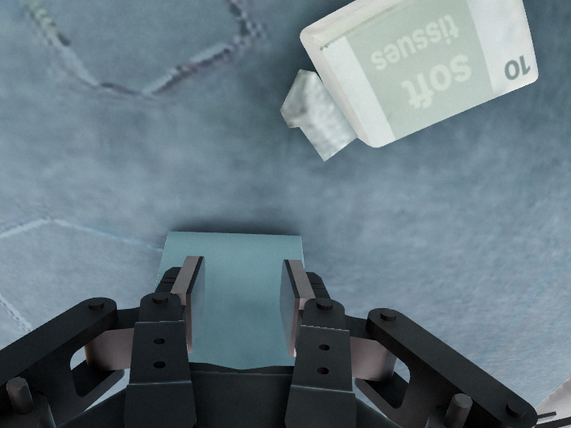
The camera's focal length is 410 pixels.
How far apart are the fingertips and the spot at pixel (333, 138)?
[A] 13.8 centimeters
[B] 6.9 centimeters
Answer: B
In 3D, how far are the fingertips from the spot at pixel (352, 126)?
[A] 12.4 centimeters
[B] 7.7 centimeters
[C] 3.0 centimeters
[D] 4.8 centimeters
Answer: B
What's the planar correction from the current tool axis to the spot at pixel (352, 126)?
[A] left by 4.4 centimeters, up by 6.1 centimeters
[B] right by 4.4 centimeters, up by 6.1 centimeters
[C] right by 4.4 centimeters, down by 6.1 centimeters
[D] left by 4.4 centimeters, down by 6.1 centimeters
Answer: B
